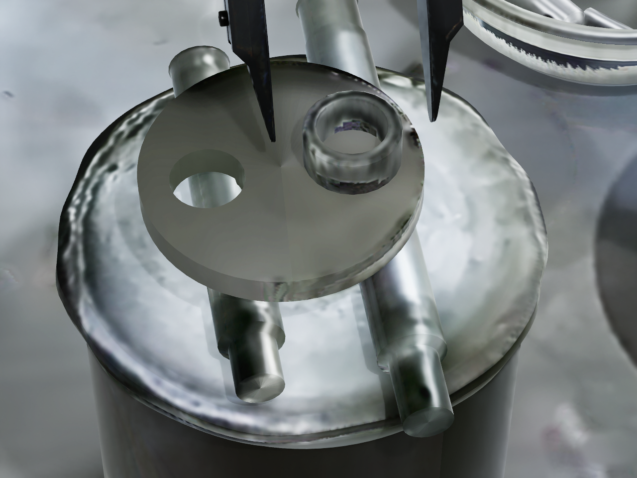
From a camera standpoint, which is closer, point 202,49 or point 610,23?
point 202,49

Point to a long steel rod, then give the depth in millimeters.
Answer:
(410, 304), 749 millimeters

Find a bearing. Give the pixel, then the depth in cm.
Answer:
[365,169], 75.1 cm

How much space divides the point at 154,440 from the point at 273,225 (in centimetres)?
9.6

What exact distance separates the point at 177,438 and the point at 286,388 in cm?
4.9

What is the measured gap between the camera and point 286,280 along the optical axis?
29.10 inches

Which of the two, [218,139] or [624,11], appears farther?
[624,11]

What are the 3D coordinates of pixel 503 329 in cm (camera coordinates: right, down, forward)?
(6.3, 3.1, 77.3)

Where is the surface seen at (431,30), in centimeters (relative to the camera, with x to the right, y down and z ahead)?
(3.7, -6.9, 74.6)

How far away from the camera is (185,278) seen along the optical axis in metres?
0.79

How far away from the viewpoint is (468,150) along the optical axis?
2.696ft

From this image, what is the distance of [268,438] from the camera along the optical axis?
75.0 centimetres

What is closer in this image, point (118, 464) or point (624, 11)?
point (118, 464)

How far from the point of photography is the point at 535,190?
814 millimetres

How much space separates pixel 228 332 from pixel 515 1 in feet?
1.43

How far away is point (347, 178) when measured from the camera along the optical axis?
75.4 cm

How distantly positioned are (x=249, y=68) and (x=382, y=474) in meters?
0.15

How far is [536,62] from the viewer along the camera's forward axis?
42.86 inches

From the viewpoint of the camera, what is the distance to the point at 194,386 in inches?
29.81
